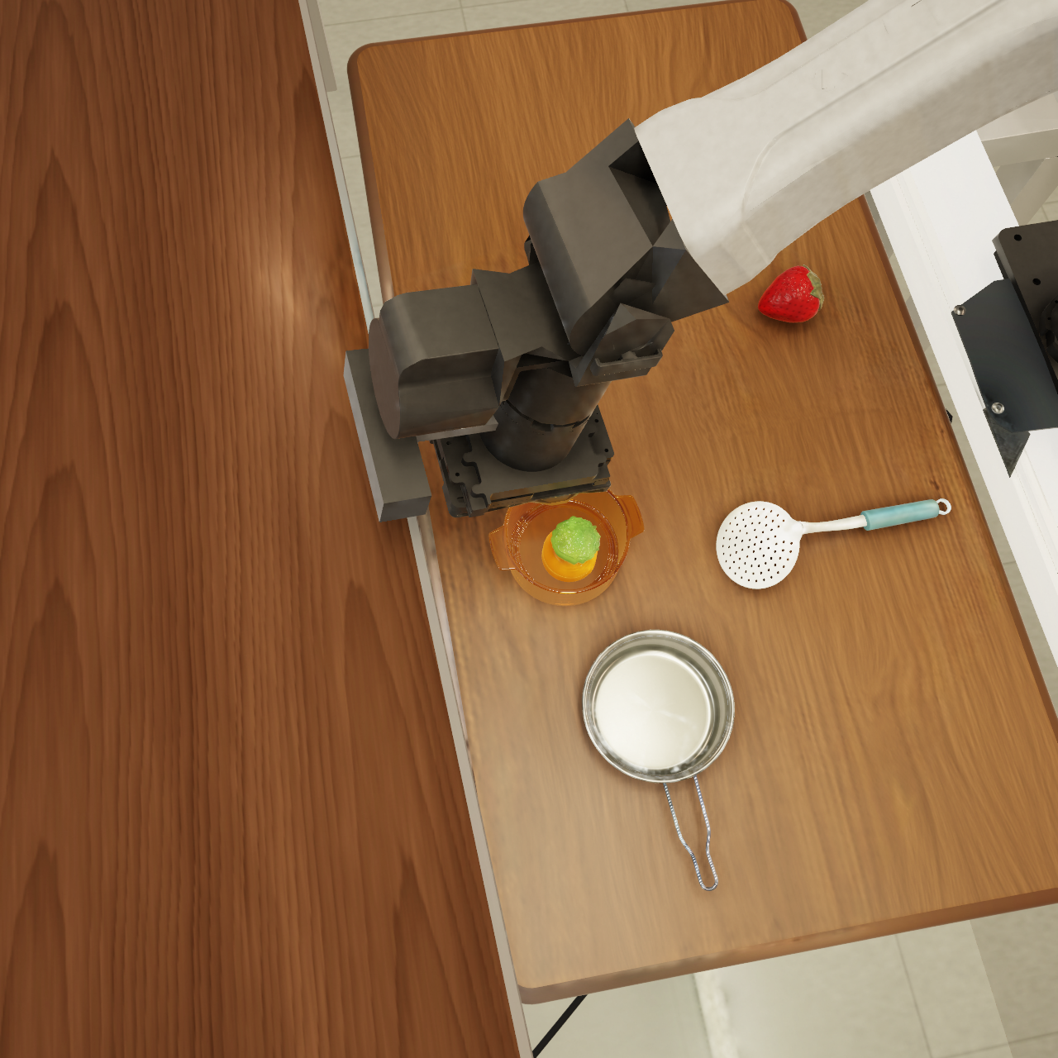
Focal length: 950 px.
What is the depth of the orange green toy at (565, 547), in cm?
65.1
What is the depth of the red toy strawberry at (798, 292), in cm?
67.0
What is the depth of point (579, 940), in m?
0.578
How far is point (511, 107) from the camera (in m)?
0.789
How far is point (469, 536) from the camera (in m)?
0.663
